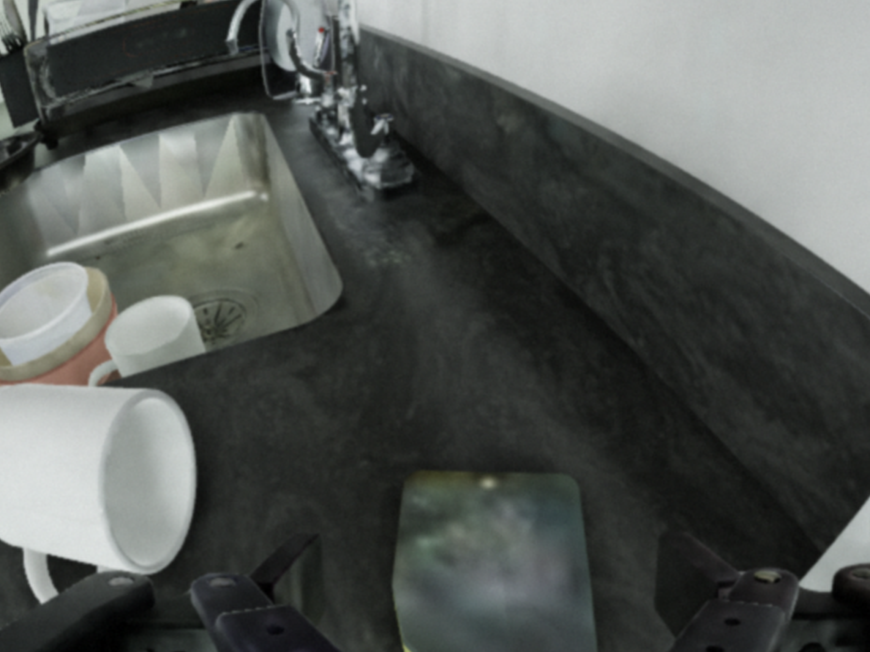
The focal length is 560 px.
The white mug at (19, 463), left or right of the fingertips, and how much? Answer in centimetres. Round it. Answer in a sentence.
The side-to-side move that centers the gripper on the white mug at (19, 463) is 16 centimetres left.

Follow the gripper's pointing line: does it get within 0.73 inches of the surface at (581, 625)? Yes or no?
no

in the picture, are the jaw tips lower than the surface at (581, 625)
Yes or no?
No.

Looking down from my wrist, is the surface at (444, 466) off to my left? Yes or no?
yes

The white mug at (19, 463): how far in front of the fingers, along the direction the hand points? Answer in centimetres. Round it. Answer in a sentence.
Projected onto the approach axis, the distance from the fingertips to the white mug at (19, 463) comes to 1 centimetre.

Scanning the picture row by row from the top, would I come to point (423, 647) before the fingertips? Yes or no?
No.

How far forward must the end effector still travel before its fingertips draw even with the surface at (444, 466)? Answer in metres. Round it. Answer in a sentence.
The forward distance from the fingertips along the tool axis to the surface at (444, 466) is 0.10 metres.

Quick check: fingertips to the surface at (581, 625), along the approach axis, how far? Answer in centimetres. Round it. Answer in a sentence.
Along where the gripper points, the separation between its tips and the surface at (581, 625) is 3 centimetres.

